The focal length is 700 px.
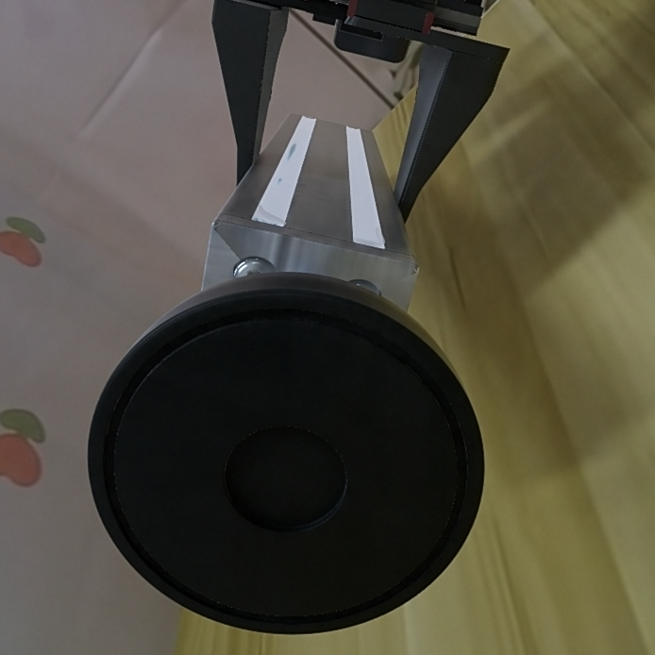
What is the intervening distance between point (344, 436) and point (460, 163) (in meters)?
0.38

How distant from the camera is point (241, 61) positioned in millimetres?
261

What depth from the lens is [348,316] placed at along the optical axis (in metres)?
0.09

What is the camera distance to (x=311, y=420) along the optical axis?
0.325 feet

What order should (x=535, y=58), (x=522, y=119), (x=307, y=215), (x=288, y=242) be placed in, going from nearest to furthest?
(x=288, y=242), (x=307, y=215), (x=522, y=119), (x=535, y=58)

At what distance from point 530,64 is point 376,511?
16.02 inches

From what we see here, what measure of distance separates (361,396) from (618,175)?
0.875 ft

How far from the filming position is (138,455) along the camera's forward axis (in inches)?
4.00

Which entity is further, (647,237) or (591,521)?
(647,237)

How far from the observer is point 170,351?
0.317 feet

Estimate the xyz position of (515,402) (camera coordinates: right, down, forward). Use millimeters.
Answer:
(79, 31, 292)

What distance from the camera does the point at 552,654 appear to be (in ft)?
0.72

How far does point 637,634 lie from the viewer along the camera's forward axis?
7.97 inches

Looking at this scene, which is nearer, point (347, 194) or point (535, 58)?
point (347, 194)

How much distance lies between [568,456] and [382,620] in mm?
102

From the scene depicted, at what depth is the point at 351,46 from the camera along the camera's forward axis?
0.39 metres

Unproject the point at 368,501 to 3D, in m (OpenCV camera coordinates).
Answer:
(0.006, 0.026, 0.104)
